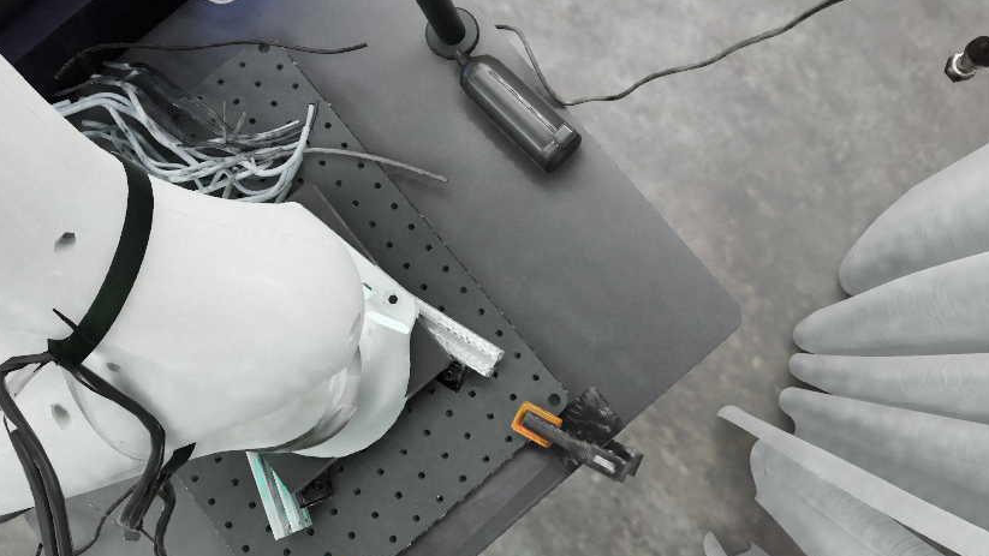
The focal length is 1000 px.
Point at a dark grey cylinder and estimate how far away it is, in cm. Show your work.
Position in the image: (508, 94)
Opposite edges: (456, 51), (568, 158)
Span in the image = √((568 - 456)² + (158 - 51)²) = 155 px
Real span ≈ 14.5 cm
Distance from the camera = focal length × real span / span in the image = 1000 × 14.5 / 155 = 93.5 cm
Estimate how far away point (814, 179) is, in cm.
171.5
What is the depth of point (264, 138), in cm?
91.5
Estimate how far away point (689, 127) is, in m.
1.749
